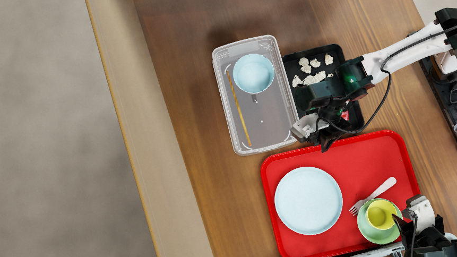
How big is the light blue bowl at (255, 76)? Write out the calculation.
Physical size ≈ 11.7 cm
Edge pixels: (239, 87), (267, 58)
Apparent size = √((267 − 239)² + (87 − 58)²) = 40 px
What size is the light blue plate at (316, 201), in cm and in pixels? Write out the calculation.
Physical size ≈ 18.5 cm
Edge pixels: (284, 176), (333, 225)
Apparent size = √((333 − 284)² + (225 − 176)²) = 69 px
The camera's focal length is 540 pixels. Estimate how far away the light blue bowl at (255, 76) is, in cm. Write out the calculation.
Distance from the camera = focal length × physical size / apparent size = 540 × 11.7 / 40 = 157.9 cm
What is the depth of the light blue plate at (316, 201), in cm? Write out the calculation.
Distance from the camera = focal length × physical size / apparent size = 540 × 18.5 / 69 = 144.8 cm
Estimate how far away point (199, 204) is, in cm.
154.1
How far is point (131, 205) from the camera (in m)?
2.32
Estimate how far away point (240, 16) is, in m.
1.68
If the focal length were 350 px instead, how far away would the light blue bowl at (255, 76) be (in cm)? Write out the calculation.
Distance from the camera = focal length × physical size / apparent size = 350 × 11.7 / 40 = 102.4 cm
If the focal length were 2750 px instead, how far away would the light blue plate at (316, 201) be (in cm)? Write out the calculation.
Distance from the camera = focal length × physical size / apparent size = 2750 × 18.5 / 69 = 737.3 cm
